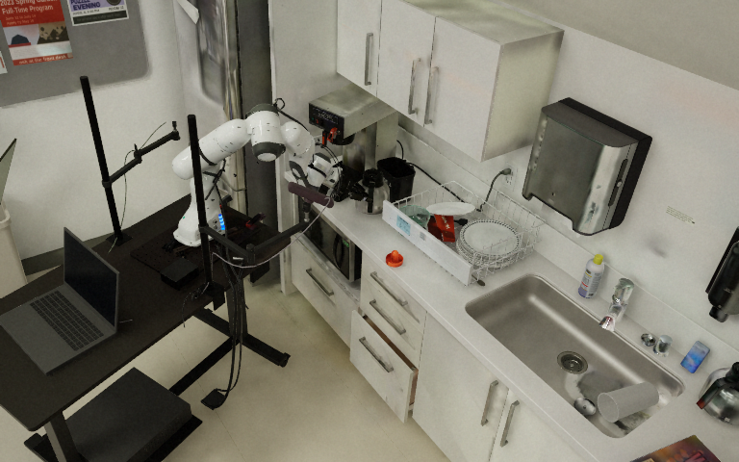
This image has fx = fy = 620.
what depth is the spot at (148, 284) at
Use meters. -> 2.37 m.
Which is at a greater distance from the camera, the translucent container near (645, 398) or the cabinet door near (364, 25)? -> The cabinet door.
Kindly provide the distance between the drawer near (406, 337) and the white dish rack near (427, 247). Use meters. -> 0.41 m.
